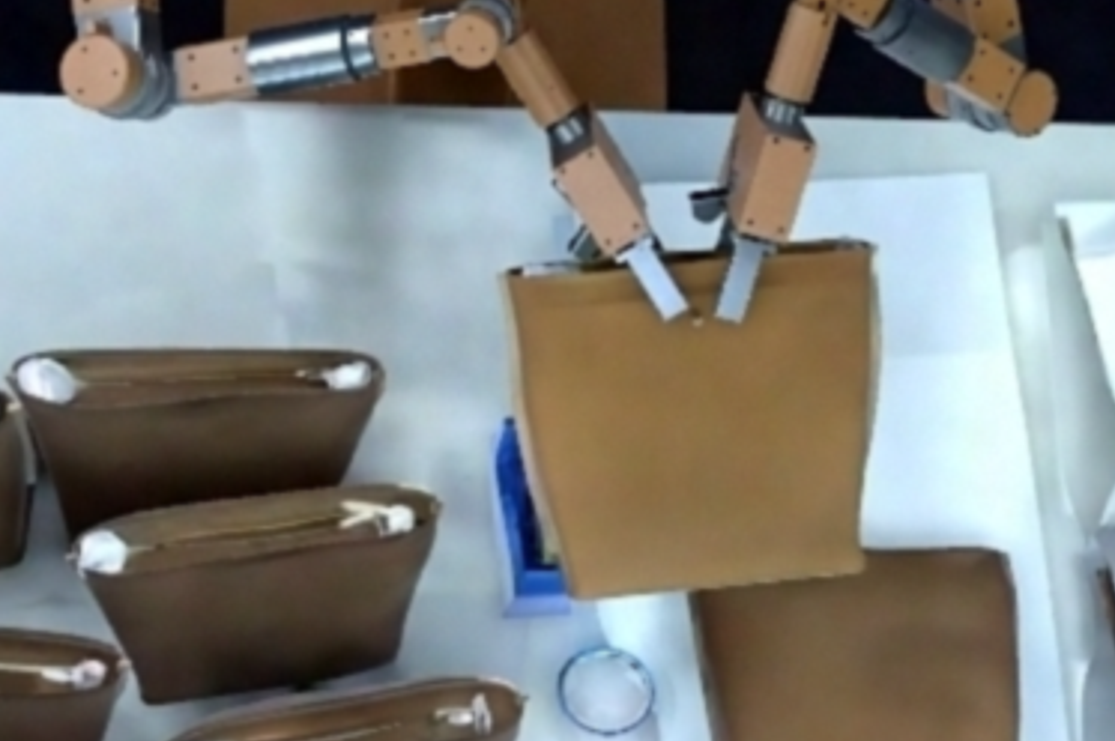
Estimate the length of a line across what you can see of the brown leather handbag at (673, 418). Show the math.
Physical size ≈ 32.0 cm
Opposite edges: (517, 434), (878, 398)
Apparent size = √((878 − 517)² + (434 − 398)²) = 363 px
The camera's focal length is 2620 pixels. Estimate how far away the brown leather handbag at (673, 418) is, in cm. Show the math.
Distance = focal length × physical size ÷ apparent size = 2620 × 32.0 ÷ 363 = 231.0 cm
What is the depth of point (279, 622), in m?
2.405
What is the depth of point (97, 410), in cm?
234.5
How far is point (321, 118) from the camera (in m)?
2.747
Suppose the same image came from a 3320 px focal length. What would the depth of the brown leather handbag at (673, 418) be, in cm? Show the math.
Distance = focal length × physical size ÷ apparent size = 3320 × 32.0 ÷ 363 = 292.7 cm
